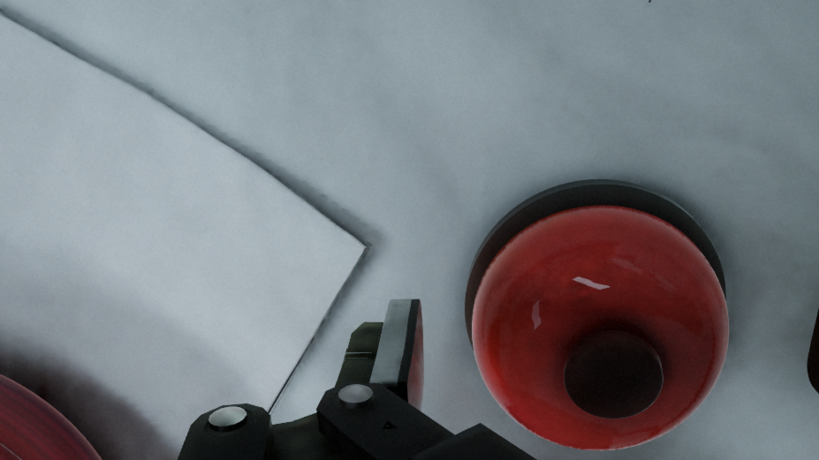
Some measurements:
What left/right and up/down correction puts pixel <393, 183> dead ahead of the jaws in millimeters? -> Left by 52 mm, up by 21 mm.
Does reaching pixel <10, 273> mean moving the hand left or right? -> Left.
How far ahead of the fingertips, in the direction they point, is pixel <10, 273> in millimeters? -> 34 mm.
